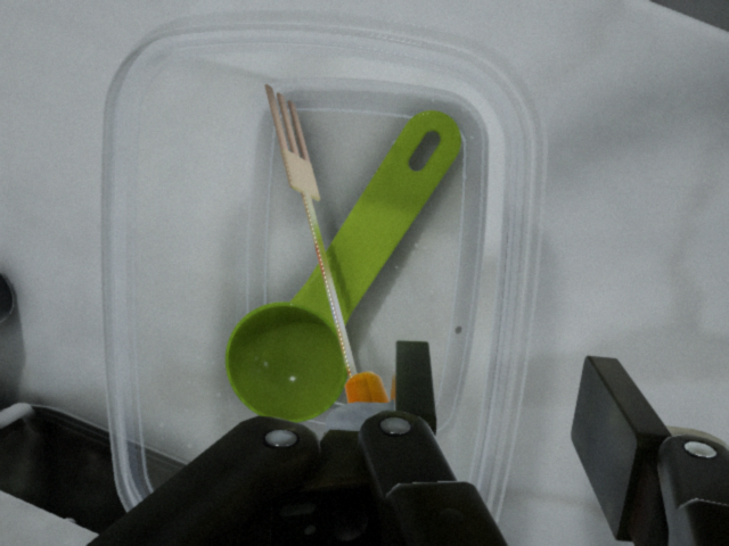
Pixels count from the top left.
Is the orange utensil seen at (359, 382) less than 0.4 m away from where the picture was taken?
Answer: yes
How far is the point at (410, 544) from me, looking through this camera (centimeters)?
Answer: 9.0 cm
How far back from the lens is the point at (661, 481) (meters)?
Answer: 0.120 m
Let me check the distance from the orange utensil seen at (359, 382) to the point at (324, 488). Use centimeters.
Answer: 9.5 cm
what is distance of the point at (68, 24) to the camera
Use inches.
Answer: 10.3 in
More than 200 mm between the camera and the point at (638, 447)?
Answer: no
